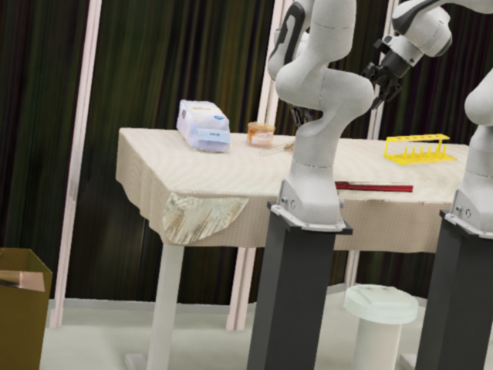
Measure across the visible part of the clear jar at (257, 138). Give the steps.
True size ≈ 7.8 cm
Edge pixels: (246, 137), (272, 140)
Size in pixels = √((272 - 246)² + (140 - 137)²) = 26 px
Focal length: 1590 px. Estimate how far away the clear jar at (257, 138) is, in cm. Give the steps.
Distance = focal length · true size / size in pixels = 1590 · 7.8 / 26 = 477.0 cm
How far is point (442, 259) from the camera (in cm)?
438.0
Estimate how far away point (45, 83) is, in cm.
485.7
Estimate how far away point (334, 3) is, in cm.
394.3
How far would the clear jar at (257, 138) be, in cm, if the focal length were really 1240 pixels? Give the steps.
Distance = focal length · true size / size in pixels = 1240 · 7.8 / 26 = 372.0 cm
